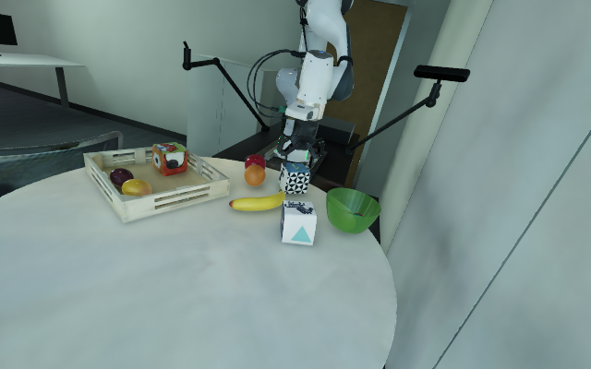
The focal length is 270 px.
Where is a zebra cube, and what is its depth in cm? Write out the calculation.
Location: (292, 231)
Edges: (296, 243), (300, 201)
Apparent span = √((300 - 296)² + (243 - 201)²) = 42 px
True span ≈ 10.5 cm
Depth = focal length × true span / apparent span = 270 × 10.5 / 42 = 67.5 cm
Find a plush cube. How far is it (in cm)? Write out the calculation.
Location: (296, 183)
Edges: (278, 177), (309, 179)
Apparent span = √((309 - 278)² + (179 - 177)²) = 31 px
True span ≈ 10.4 cm
Depth = focal length × true span / apparent span = 270 × 10.4 / 31 = 90.6 cm
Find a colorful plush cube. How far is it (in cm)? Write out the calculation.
Location: (173, 165)
Edges: (152, 159), (187, 159)
Apparent span = 187 - 152 = 35 px
True span ≈ 10.3 cm
Depth = focal length × true span / apparent span = 270 × 10.3 / 35 = 79.5 cm
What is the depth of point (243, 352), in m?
0.412
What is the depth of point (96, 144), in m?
1.011
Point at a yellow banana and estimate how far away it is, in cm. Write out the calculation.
Location: (272, 203)
Edges: (233, 208), (285, 197)
Apparent span = √((285 - 233)² + (208 - 197)²) = 53 px
True span ≈ 15.8 cm
Depth = focal length × true span / apparent span = 270 × 15.8 / 53 = 80.5 cm
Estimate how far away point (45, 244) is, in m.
0.521
